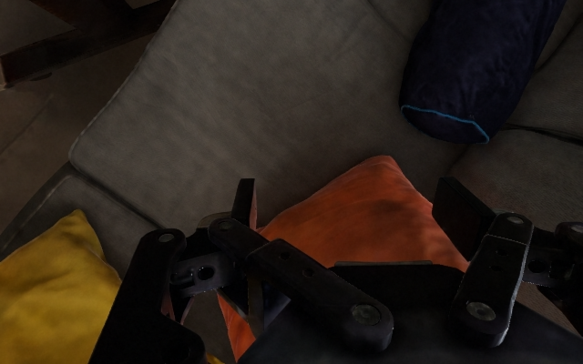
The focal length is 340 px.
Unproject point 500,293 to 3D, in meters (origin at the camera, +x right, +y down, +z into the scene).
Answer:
(0.050, 0.026, 0.081)

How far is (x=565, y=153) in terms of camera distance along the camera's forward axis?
530 mm

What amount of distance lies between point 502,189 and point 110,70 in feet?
3.57

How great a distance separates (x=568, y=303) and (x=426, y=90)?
514 mm

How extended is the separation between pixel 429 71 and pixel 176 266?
0.57 meters

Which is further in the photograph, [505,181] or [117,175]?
[117,175]

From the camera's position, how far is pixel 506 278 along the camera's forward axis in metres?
0.09

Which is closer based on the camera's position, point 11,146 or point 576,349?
point 576,349

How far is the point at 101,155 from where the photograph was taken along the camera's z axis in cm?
61.8

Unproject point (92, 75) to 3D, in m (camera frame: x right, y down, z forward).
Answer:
(-0.612, -0.326, 1.051)

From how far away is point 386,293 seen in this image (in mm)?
90

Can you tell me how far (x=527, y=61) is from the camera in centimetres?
54.1

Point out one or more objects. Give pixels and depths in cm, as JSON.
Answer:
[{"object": "dark blue bolster pillow", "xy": [484, 54], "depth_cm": 52.7}]

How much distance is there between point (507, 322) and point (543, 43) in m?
0.66

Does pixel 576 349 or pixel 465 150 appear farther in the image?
pixel 465 150

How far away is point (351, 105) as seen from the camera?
645 millimetres

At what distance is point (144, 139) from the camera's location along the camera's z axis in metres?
0.61

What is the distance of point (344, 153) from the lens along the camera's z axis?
653mm
